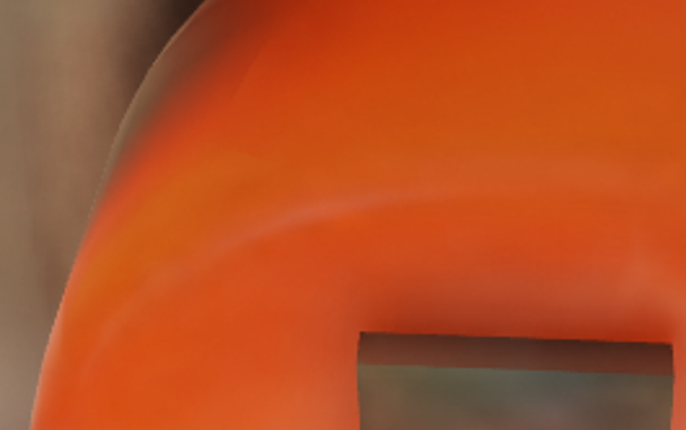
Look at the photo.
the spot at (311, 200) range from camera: 11.4cm
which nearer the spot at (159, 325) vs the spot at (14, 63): the spot at (159, 325)
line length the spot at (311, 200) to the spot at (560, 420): 2.1cm
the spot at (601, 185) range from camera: 11.1cm
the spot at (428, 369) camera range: 11.5cm
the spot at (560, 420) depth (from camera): 11.7cm
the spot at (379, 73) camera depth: 11.8cm
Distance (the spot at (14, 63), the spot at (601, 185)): 6.1cm
